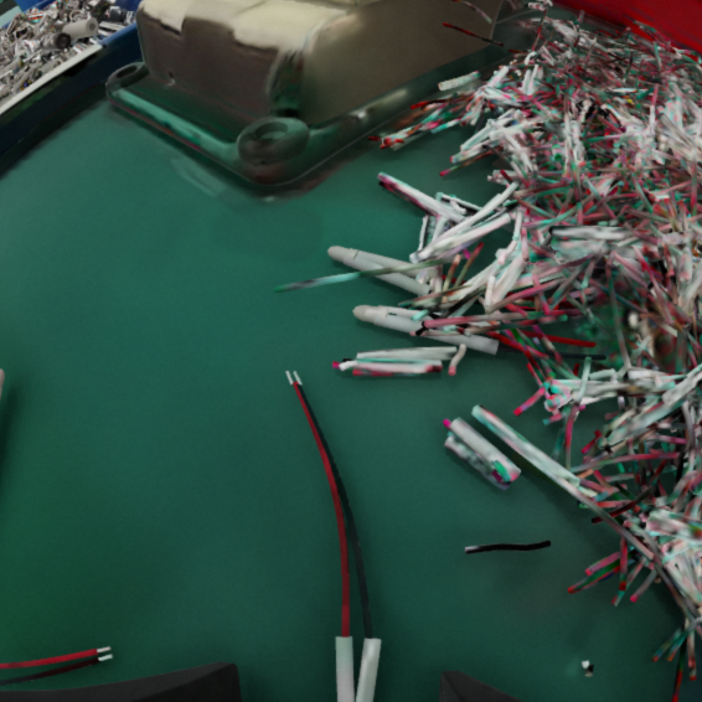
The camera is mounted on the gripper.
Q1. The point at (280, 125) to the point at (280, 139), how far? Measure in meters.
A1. 0.009

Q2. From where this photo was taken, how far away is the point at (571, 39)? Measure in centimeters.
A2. 13.6

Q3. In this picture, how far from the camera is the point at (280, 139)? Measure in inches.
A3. 4.3

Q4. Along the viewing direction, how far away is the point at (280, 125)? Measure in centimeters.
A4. 11.4

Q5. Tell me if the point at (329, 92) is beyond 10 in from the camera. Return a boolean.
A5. False

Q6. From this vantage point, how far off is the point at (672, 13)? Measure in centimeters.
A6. 15.4

